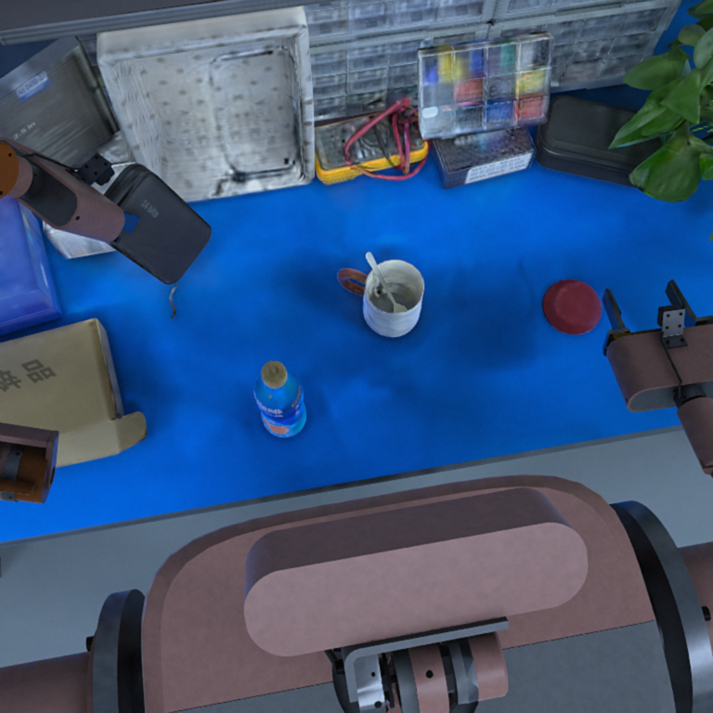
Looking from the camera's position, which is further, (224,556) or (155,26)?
(155,26)

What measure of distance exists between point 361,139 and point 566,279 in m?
0.374

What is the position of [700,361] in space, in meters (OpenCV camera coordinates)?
(0.409, 0.006, 1.018)

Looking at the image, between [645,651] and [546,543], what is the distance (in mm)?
190

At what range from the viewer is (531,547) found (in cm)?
38.1

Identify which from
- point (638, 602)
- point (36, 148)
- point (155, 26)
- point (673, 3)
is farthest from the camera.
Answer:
point (673, 3)

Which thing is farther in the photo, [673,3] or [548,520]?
[673,3]

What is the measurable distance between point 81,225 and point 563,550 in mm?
694

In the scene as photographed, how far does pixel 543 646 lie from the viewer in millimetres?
519

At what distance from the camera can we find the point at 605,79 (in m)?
1.368

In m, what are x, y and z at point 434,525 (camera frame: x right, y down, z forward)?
(0.036, 0.077, 0.392)

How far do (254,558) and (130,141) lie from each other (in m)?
0.869

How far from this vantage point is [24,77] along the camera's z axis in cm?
104.7

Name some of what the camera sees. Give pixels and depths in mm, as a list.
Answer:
- clear parts box (451, 80): 1217 mm
- green potted plant (664, 168): 1207 mm
- blue drink bottle (281, 418): 1084 mm

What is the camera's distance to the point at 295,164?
131.8cm

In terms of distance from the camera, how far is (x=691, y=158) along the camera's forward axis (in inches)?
46.19

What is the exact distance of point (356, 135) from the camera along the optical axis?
1.281 metres

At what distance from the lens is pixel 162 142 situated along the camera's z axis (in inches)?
50.70
